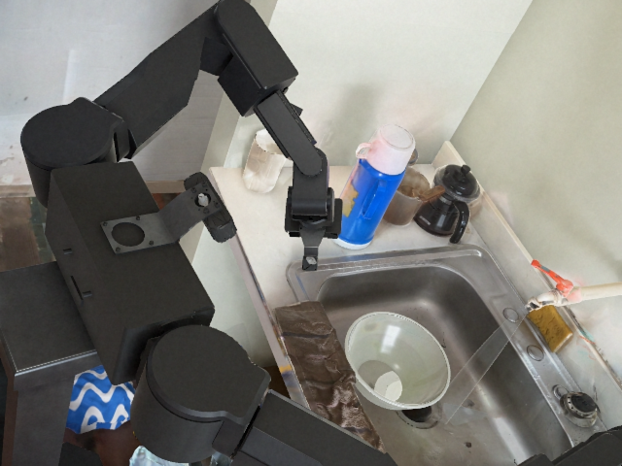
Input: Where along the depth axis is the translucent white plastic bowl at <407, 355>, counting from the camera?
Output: 5.2 feet
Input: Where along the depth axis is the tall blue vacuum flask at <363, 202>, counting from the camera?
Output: 5.1 feet
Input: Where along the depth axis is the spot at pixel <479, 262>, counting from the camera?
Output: 5.8 feet
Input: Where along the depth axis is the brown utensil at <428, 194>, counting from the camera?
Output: 5.4 feet
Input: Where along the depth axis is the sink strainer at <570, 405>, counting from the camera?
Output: 5.0 feet
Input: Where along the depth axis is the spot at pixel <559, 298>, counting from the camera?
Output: 4.4 feet
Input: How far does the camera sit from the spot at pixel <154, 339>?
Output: 2.7 feet
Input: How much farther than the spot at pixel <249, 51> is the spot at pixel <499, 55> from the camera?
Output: 1.9 feet
